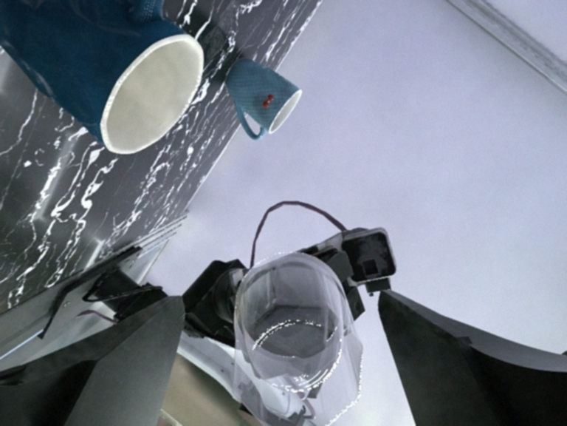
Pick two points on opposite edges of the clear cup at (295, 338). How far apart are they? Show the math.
Actual span ≈ 4.4 cm
Edges: (235, 338), (361, 340)
Apparent span = sqrt((361 - 235)^2 + (340 - 338)^2) = 126 px
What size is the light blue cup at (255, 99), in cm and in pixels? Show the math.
Actual span ≈ 11.8 cm
Edges: (225, 79), (285, 119)
Apparent span = sqrt((285 - 225)^2 + (119 - 79)^2) = 72 px
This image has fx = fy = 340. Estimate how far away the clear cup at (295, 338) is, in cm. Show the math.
Depth = focal length * actual span / apparent span = 340 * 4.4 / 126 = 11.9 cm
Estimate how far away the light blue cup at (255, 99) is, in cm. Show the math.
Depth = focal length * actual span / apparent span = 340 * 11.8 / 72 = 55.7 cm
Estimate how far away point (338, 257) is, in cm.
27.1
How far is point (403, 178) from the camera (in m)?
0.79
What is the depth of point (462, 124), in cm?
73.0
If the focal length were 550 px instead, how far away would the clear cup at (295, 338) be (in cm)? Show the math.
Depth = focal length * actual span / apparent span = 550 * 4.4 / 126 = 19.2 cm
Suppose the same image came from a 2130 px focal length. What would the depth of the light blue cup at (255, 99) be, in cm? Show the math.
Depth = focal length * actual span / apparent span = 2130 * 11.8 / 72 = 349.1 cm
